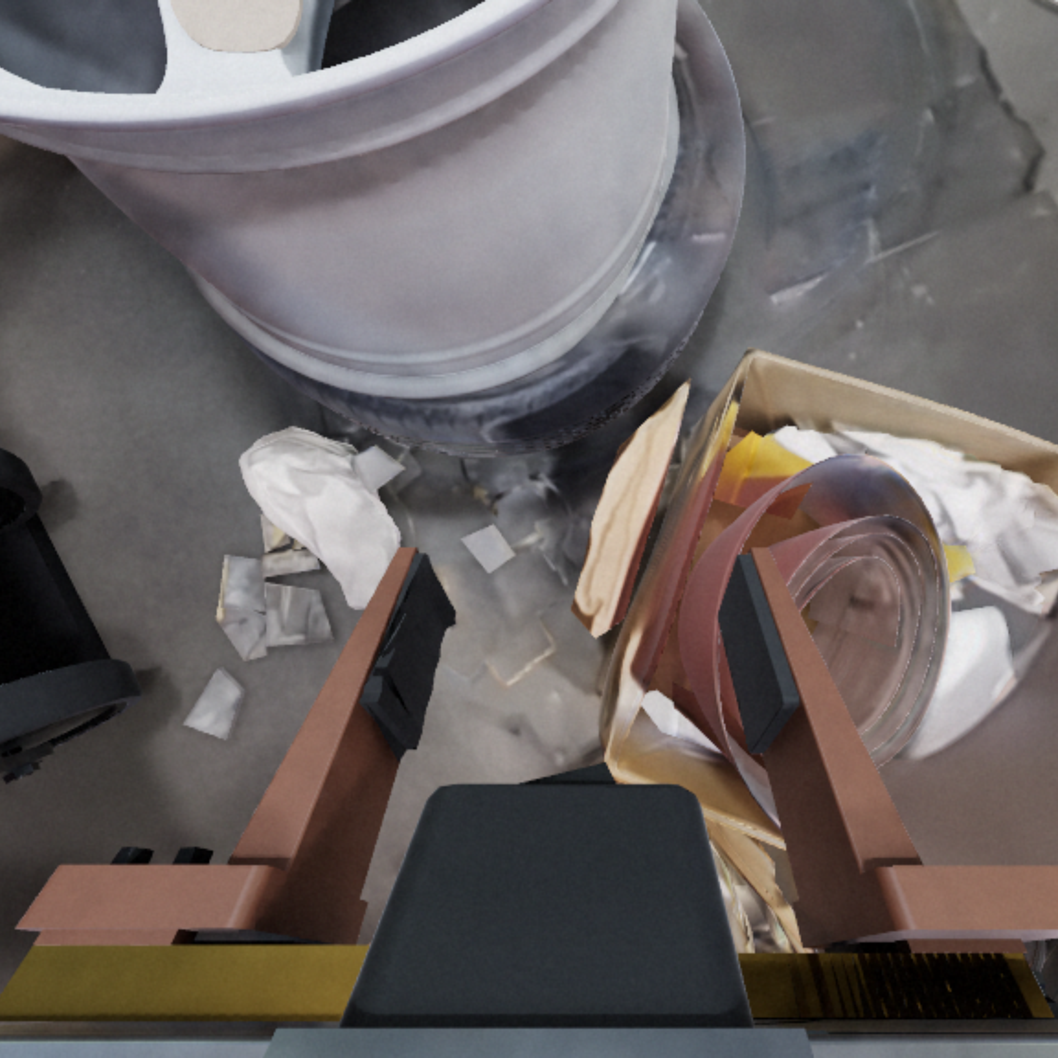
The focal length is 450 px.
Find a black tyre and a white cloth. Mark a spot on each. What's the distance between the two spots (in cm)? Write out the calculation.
Black tyre: pixel (528, 417), depth ≈ 42.4 cm
White cloth: pixel (289, 461), depth ≈ 42.6 cm
Offset across the image ≈ 23.2 cm
Depth offset = 42.6 - 42.4 = 0.2 cm
Distance = sqrt(offset across the image^2 + depth offset^2) = sqrt(23.2^2 + 0.2^2) = 23.2 cm
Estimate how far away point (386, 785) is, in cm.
8.9
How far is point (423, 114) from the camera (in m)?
0.183
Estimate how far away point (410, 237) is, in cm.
25.9
